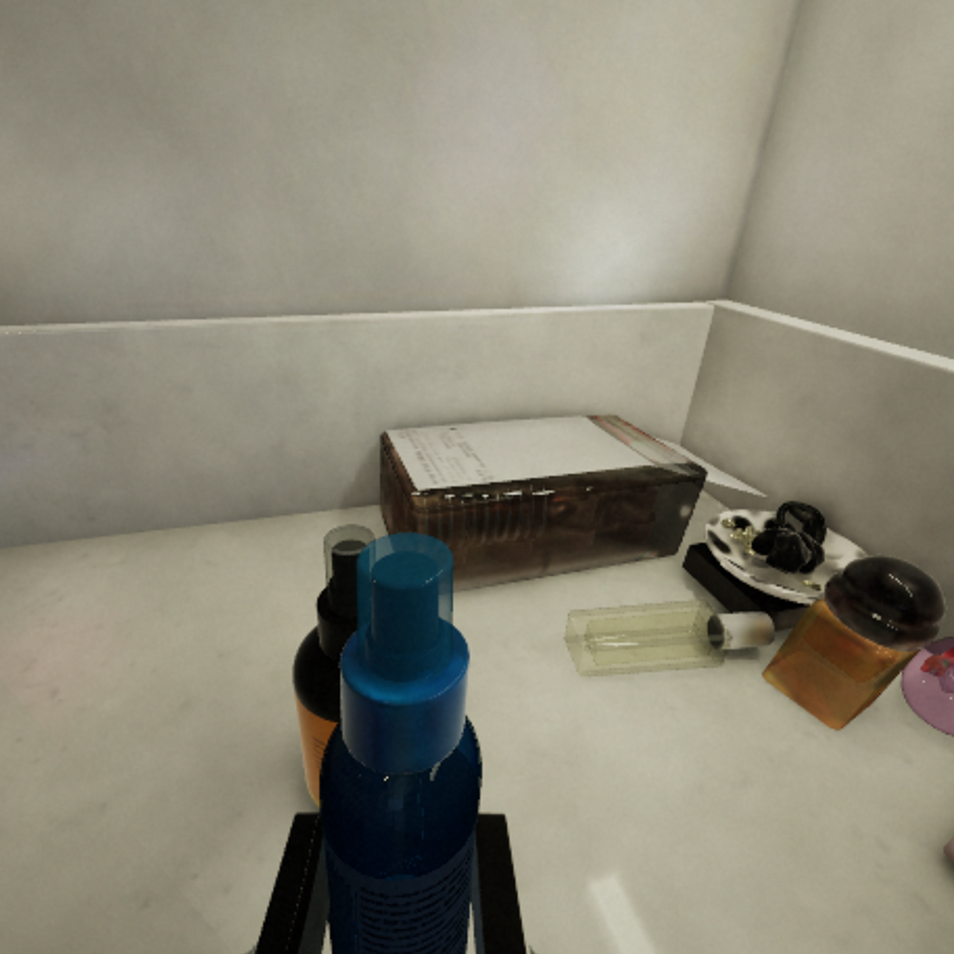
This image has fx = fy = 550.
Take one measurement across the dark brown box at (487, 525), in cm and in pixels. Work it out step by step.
True size ≈ 21.4 cm
Opposite edges: (380, 512), (678, 548)
Size in pixels = √((678 − 380)² + (548 − 512)²) = 300 px
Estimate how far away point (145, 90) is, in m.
0.312
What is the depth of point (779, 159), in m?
0.409
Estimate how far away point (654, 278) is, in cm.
44.5
